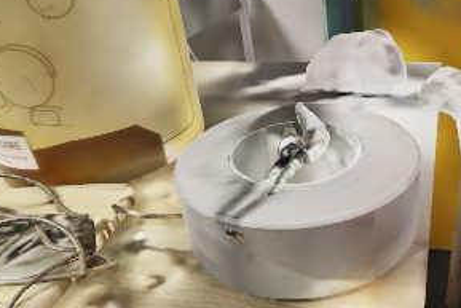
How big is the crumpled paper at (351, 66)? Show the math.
Physical span ≈ 9.9 cm
Endpoints: (306, 73), (403, 59)
Span in pixels = sqrt((403 - 306)^2 + (73 - 59)^2) = 98 px
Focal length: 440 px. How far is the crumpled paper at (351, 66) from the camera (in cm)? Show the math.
Depth = focal length * physical span / span in pixels = 440 * 9.9 / 98 = 44.4 cm
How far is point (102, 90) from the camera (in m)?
0.30
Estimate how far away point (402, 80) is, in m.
0.44
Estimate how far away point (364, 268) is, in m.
0.22
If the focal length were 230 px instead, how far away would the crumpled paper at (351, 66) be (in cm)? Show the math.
Depth = focal length * physical span / span in pixels = 230 * 9.9 / 98 = 23.2 cm
